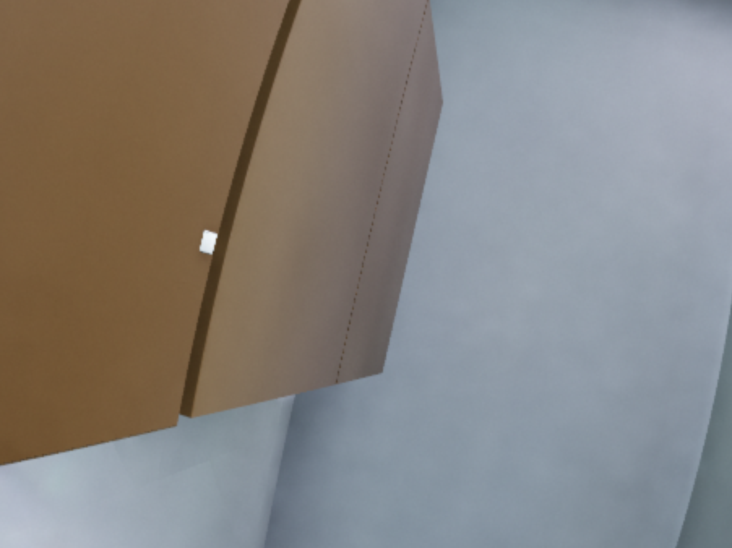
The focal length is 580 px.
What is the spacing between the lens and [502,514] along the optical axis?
1.514 meters

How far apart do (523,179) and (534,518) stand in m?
0.981

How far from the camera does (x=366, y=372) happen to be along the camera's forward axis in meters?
1.000

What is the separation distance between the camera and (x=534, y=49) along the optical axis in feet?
5.501

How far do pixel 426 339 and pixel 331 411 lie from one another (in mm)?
342

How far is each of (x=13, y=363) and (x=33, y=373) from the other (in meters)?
0.013

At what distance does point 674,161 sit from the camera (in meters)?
1.555

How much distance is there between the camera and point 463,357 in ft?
5.231

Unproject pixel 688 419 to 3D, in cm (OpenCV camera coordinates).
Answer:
(92.6, 41.3, 145.1)

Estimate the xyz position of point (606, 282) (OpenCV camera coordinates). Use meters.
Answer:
(0.680, 0.021, 1.549)

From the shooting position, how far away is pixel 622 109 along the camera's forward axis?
5.261 ft

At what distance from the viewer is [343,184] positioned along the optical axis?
0.619m

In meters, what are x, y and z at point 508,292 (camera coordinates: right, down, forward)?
(0.401, 0.051, 1.596)

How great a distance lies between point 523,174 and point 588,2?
66.2cm

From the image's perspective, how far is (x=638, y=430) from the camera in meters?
1.476

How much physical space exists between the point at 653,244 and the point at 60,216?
1.634 metres

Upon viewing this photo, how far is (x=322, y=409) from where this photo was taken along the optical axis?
164.6cm

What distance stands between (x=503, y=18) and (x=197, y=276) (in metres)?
1.689
